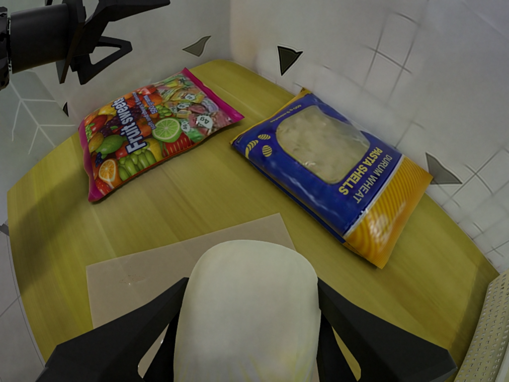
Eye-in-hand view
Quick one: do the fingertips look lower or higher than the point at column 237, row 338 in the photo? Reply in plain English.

In the photo, the fingertips appear higher than the point at column 237, row 338.

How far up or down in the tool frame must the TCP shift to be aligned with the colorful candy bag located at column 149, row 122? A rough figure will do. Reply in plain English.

For the arm to point straight at the colorful candy bag located at column 149, row 122, its up/down shift in the gripper's frame is 7 cm up.

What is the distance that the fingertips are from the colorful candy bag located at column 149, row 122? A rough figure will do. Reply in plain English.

Distance from the claw tips to the colorful candy bag located at column 149, row 122 is estimated at 30 cm.

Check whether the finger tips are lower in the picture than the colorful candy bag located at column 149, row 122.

Yes.

